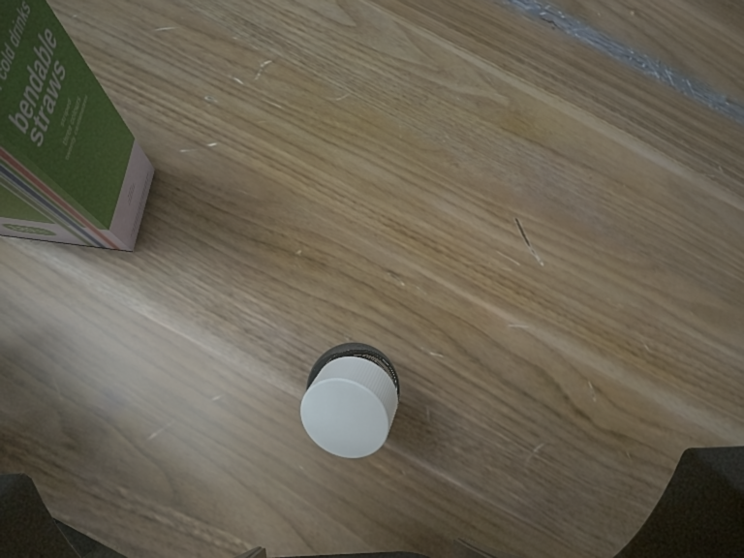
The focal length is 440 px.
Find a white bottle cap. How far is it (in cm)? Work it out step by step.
Position in the image: (346, 399)
Endpoints: (332, 454), (364, 359)
Size in pixels = sqrt((364 - 332)^2 + (454 - 359)^2) = 100 px
True size: about 4.1 cm
Distance = focal length * true size / size in pixels = 440 * 4.1 / 100 = 18.0 cm
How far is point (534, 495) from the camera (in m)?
0.266
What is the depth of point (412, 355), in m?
0.277
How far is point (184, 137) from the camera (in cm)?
29.3
